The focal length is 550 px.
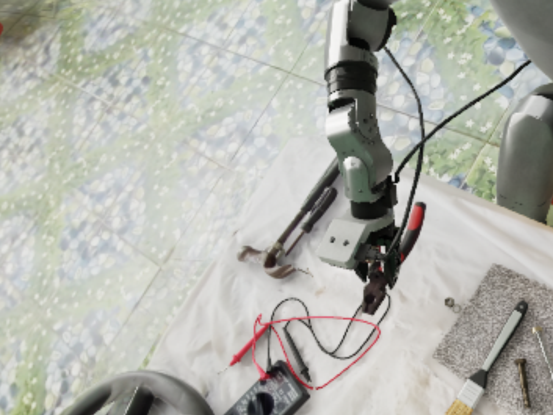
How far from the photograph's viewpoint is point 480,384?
2.159 ft

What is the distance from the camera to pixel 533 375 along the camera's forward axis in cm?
63.5

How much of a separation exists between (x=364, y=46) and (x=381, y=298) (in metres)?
0.327

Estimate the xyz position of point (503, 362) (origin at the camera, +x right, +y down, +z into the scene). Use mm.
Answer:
(290, 199, 661)

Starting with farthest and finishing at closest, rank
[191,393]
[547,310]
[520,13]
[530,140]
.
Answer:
[191,393] → [530,140] → [547,310] → [520,13]

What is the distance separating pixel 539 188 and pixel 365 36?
38.0 cm

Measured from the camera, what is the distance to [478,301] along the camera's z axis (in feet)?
2.338

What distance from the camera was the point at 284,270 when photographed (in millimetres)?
889

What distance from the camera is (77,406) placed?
3.238ft

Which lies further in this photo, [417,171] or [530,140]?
[530,140]

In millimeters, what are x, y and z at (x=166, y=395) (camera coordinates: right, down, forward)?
(-167, 296, 893)

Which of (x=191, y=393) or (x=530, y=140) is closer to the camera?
(x=530, y=140)

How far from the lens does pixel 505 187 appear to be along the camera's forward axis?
0.851 metres

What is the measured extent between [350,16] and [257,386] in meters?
0.532

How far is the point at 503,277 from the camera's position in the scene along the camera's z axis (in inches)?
27.85

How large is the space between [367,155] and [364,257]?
119 mm

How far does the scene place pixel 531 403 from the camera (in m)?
0.622

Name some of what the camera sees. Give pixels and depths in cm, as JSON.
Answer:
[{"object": "black multimeter", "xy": [249, 414], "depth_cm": 80.9}]
